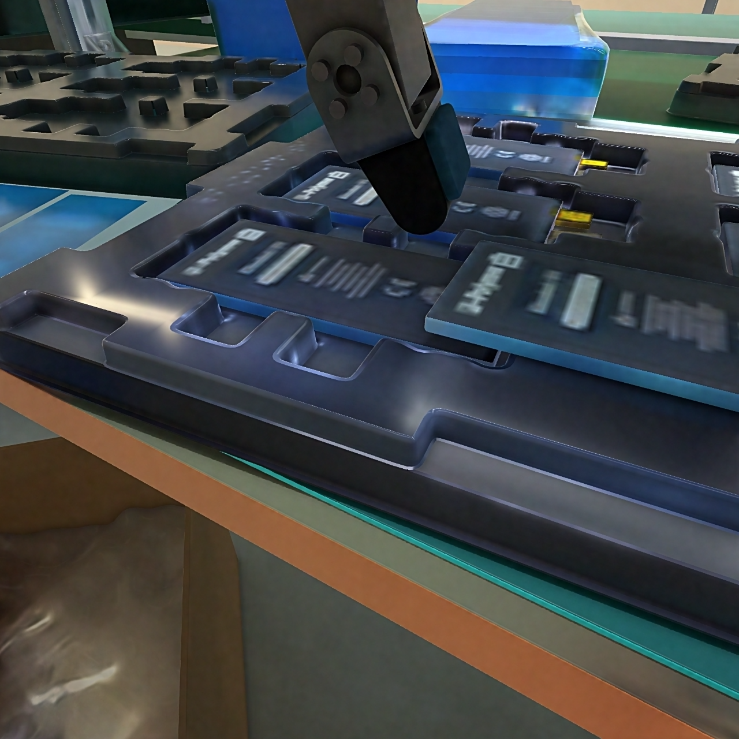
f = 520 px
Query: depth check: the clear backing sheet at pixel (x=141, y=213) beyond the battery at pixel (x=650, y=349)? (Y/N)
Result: Y.
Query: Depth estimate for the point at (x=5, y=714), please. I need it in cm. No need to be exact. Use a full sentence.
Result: From the look of it, the point at (x=5, y=714) is 56 cm from the camera.
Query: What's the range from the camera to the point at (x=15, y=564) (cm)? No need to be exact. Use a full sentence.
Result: Seen from the camera, the point at (x=15, y=564) lies at a depth of 70 cm.
